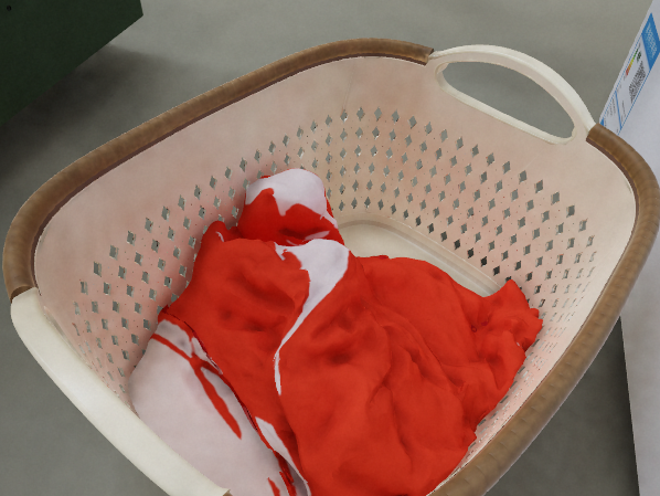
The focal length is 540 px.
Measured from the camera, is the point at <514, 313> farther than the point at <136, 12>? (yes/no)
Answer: No.
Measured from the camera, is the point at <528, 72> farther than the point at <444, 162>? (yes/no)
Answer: No.
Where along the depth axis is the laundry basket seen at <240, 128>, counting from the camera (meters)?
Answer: 0.331 metres.
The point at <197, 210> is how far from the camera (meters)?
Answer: 0.336 metres.
